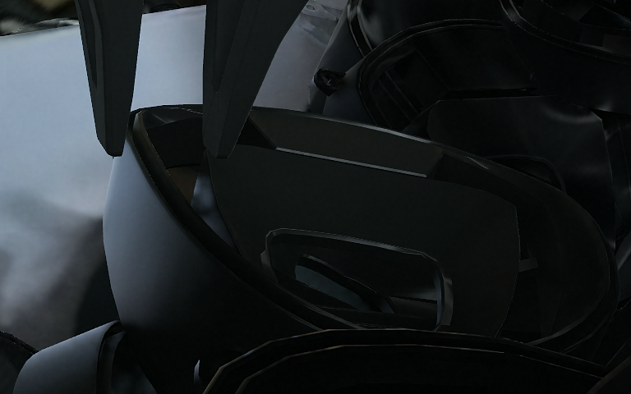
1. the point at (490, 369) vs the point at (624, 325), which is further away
The point at (624, 325).
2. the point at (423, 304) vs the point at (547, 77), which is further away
The point at (547, 77).
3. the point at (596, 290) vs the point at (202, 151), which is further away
The point at (202, 151).
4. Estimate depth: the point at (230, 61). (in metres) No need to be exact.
0.31 metres.
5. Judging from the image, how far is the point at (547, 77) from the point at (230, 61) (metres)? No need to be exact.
0.25 metres.
